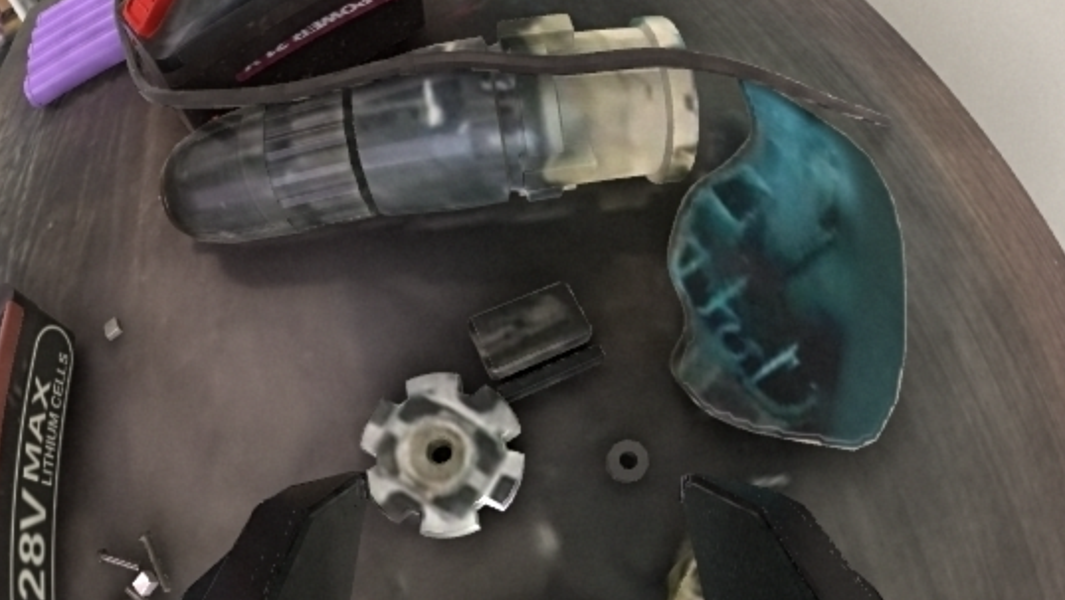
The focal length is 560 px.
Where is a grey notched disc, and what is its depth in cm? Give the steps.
Position in the image: (400, 476)
Edge pixels: (425, 374), (462, 534)
Size in pixels = sqrt((462 - 425)^2 + (534 - 374)^2) = 164 px
Actual size ≈ 4.2 cm
Depth = focal length * actual size / size in pixels = 560 * 4.2 / 164 = 14.3 cm
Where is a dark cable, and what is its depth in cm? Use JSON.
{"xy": [679, 60], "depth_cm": 12.0}
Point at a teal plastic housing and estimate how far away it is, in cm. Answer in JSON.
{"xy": [759, 331], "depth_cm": 14.0}
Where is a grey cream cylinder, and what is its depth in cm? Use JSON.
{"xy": [371, 157], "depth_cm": 13.3}
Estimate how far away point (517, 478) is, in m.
0.134
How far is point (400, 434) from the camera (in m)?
0.138
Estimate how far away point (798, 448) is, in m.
0.147
